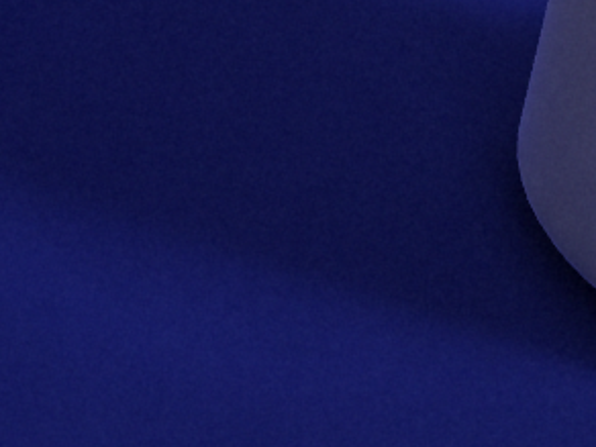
distance from camera to the point at column 209, row 343?
about 270 millimeters
distance from camera to the point at column 139, row 203?
about 294 millimeters
Which has the larger distance to the camera, the point at column 39, row 356 or the point at column 327, row 174?
the point at column 327, row 174
Can you see whether the point at column 41, row 215 or the point at column 211, row 1 is farther from the camera?
the point at column 211, row 1
